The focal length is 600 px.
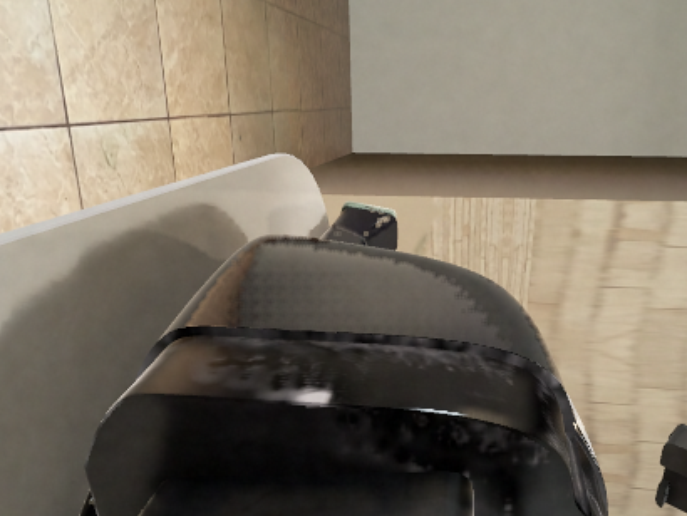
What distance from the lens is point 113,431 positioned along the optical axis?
11.8 cm

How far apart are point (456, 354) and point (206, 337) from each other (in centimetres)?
5.5

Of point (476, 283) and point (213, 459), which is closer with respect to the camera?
point (213, 459)

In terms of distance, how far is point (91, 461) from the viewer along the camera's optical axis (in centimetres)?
12.1

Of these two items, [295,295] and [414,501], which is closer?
[414,501]

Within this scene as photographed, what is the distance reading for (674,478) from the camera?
383mm

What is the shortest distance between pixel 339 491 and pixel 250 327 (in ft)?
0.136

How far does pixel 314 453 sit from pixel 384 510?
0.018 metres

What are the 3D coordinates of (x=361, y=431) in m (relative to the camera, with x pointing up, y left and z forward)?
(-0.033, -0.004, 0.113)

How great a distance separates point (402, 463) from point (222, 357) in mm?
43

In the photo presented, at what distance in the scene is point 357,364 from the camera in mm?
124

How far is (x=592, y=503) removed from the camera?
0.117 metres

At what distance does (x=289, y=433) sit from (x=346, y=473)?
0.014 metres

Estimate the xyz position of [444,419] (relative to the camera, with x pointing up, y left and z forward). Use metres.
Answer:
(-0.031, -0.019, 0.110)

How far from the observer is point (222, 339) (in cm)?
13.3

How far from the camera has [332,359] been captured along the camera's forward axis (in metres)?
0.126

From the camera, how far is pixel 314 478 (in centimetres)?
11.4

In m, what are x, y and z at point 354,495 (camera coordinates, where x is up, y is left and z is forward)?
(-0.044, -0.002, 0.108)

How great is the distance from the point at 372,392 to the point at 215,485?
0.114 feet

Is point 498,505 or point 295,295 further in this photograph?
point 295,295

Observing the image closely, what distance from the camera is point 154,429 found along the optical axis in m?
0.117
